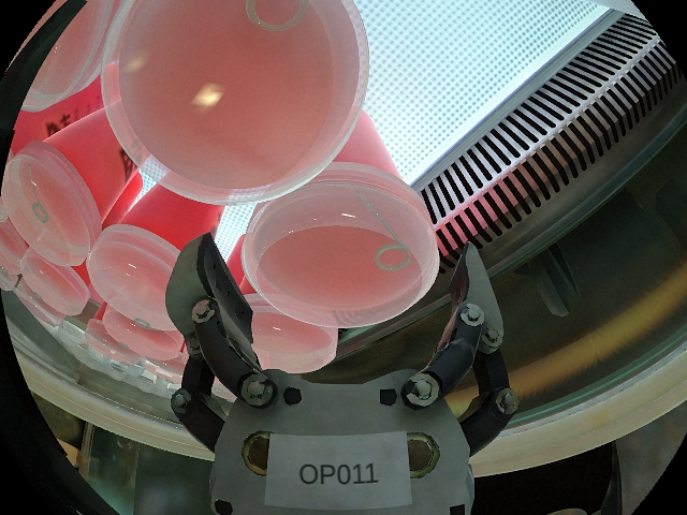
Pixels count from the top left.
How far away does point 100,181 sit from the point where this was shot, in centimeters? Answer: The depth is 11.2 centimeters.
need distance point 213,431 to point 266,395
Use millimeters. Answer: They're about 26 millimeters apart.
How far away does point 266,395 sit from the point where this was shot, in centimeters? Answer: About 6.0 centimeters.
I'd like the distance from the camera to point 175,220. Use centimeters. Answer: Roughly 14.8 centimeters from the viewpoint.
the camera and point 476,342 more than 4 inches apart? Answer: No.
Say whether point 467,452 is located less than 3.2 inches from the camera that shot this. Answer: Yes.
